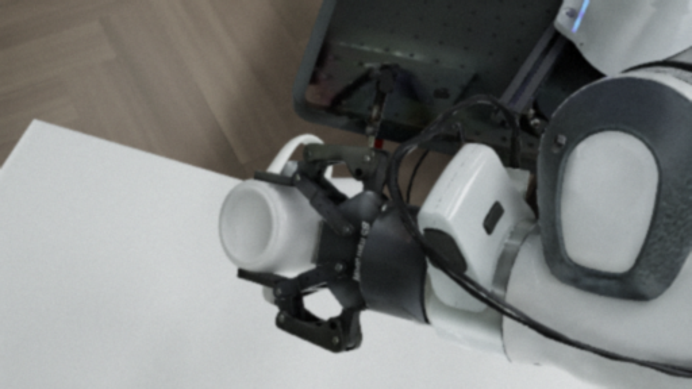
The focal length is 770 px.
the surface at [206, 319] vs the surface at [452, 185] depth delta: 14.5 inches
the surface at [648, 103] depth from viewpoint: 14.3 inches
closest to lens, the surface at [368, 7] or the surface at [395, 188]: the surface at [395, 188]
